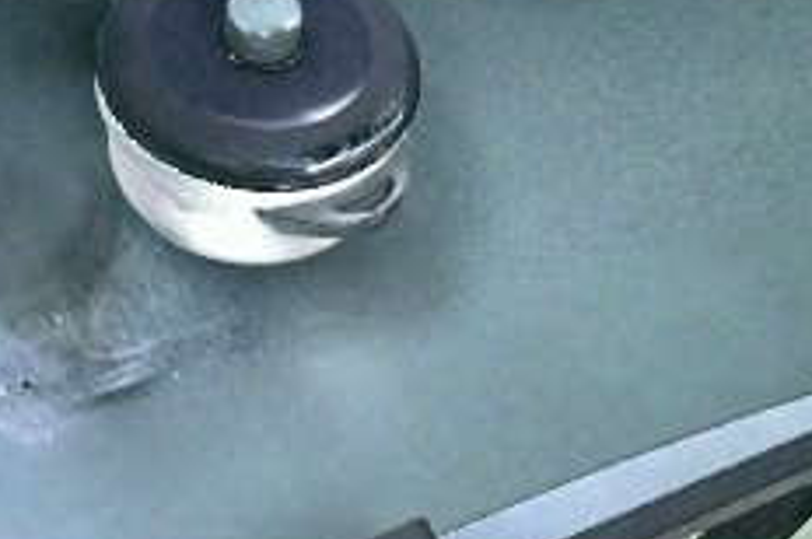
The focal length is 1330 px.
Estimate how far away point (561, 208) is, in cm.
54.9
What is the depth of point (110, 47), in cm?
47.0
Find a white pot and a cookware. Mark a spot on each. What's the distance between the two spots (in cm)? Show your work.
White pot: at (253, 222), depth ≈ 47.7 cm
Cookware: at (239, 82), depth ≈ 46.6 cm
Difference in the image plane ≈ 4.9 cm
Depth difference = 47.7 - 46.6 = 1.1 cm
Total distance = √(difference in the image plane² + depth difference²) = √(4.9² + 1.1²) = 5.0 cm
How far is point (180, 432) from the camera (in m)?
0.470
